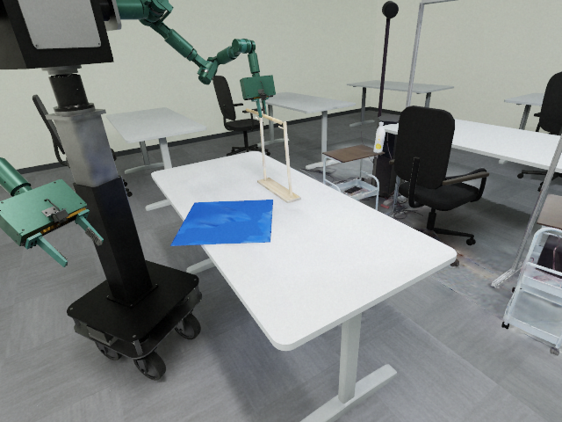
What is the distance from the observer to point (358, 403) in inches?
57.32

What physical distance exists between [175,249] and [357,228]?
176.5 centimetres

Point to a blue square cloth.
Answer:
(255, 222)

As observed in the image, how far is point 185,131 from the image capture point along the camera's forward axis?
10.222 feet

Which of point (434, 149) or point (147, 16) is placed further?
point (434, 149)

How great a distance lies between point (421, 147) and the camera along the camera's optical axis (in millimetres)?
2097

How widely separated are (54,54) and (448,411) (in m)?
2.030

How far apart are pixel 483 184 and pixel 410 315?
1036 mm

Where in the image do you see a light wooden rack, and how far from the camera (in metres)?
(272,187), 1.761 metres

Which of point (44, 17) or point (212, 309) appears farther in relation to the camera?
point (212, 309)

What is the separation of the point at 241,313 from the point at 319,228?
2.994ft

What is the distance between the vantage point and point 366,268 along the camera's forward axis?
1126 millimetres

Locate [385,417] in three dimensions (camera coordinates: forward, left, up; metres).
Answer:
(1.410, -0.449, -0.881)

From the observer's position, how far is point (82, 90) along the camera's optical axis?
1.206 metres

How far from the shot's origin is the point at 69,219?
0.764m

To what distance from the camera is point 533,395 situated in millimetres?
1466

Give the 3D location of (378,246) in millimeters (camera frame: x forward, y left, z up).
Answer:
(1241, -369, -134)

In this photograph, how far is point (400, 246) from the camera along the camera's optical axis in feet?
4.051
